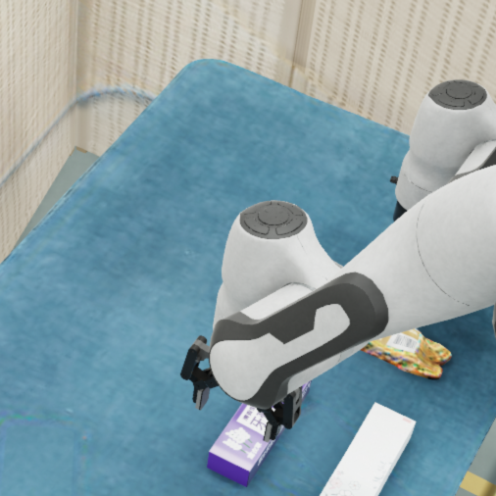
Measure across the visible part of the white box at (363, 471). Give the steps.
True size ≈ 6.1 cm
Edge pixels: (342, 459), (384, 483)
Apparent size = sqrt((384 - 342)^2 + (483 - 459)^2) = 48 px
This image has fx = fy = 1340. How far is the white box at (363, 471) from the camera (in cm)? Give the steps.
Distance = focal length * true size / apparent size = 1340 * 6.1 / 48 = 170.3 cm
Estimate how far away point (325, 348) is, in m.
1.216
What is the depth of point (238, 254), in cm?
136.8
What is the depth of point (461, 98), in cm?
166.4
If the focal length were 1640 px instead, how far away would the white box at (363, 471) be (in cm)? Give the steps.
Distance = focal length * true size / apparent size = 1640 * 6.1 / 48 = 208.4 cm
